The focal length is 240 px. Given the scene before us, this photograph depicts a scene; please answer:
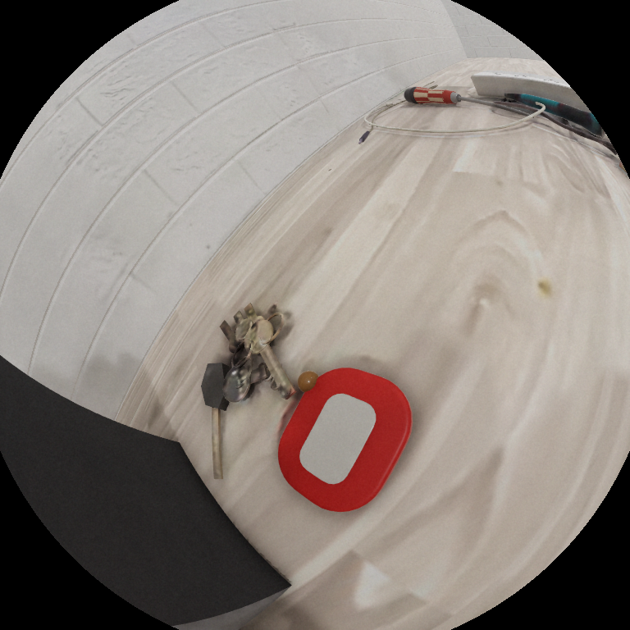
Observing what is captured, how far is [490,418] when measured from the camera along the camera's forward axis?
2.79 inches

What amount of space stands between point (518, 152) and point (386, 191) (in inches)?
5.73

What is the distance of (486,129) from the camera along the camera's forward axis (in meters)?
0.147

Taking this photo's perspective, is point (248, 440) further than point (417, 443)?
Yes

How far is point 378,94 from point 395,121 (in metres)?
0.223

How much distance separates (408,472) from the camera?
0.077 metres

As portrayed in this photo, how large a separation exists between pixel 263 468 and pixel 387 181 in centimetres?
24.2

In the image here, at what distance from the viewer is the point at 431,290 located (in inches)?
4.54

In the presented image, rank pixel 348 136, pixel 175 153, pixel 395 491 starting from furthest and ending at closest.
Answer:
pixel 348 136 → pixel 175 153 → pixel 395 491

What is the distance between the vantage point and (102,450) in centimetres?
7.9

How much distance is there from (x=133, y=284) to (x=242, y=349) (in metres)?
0.196

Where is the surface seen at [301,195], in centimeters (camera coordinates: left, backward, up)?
(1.6, -25.8, 14.3)

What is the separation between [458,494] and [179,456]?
0.581 feet

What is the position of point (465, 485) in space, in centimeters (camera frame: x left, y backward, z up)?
(-5.9, -6.2, -6.7)

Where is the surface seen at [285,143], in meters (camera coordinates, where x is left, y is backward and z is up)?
(0.045, -0.298, 0.265)

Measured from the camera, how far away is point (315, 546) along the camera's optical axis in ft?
0.241

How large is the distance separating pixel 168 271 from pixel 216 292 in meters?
0.093

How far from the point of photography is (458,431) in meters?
0.076

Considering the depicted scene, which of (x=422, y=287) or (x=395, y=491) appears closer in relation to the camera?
(x=395, y=491)

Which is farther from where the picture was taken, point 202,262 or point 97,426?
point 202,262

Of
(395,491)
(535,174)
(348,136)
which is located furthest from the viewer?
(348,136)

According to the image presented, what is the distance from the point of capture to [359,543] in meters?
0.067

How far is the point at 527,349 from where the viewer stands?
0.242ft
